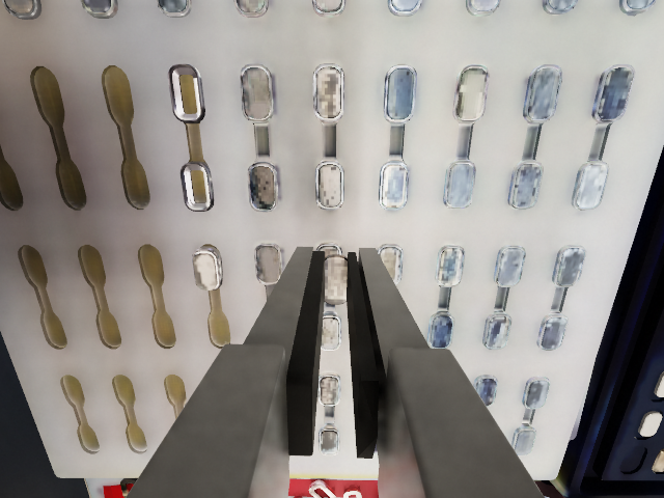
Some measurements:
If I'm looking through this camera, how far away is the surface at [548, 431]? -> 134 mm
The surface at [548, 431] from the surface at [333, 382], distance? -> 94 mm
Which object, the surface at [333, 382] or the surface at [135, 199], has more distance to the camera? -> the surface at [333, 382]
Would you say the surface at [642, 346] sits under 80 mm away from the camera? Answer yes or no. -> no
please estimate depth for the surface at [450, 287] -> 113 mm
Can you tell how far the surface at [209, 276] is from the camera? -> 109 mm
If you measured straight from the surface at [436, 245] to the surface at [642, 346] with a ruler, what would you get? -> 107 mm
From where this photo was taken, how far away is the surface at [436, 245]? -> 107 mm
